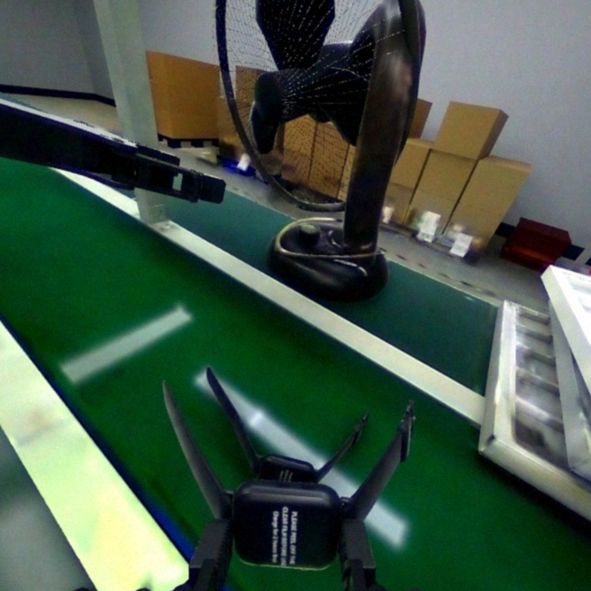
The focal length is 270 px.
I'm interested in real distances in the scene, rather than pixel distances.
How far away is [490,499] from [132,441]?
0.32 meters

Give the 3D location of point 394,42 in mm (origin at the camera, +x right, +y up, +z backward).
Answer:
(112, 279, -310)

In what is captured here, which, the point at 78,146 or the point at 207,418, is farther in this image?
the point at 207,418

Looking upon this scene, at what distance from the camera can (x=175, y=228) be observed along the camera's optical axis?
569mm

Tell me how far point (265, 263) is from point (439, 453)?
38.4 centimetres

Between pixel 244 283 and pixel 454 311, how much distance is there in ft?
1.19

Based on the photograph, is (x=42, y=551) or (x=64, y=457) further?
(x=64, y=457)

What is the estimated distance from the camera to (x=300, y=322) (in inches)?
15.53

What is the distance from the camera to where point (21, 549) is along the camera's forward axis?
0.18 metres

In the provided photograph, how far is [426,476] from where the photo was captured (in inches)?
9.61

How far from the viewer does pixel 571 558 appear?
0.674 feet

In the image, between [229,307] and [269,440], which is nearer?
[269,440]

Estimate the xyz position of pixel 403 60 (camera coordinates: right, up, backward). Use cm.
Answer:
(12.2, 26.0, -31.0)

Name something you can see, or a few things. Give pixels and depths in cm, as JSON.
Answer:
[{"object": "black smartwatch", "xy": [287, 529], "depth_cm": 10.1}, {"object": "black desk fan", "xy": [317, 257], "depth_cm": 43.7}]

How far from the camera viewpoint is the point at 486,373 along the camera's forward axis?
0.36 meters

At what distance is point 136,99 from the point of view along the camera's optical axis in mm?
458

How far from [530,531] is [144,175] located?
0.40 m

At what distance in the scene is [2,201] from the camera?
574 mm
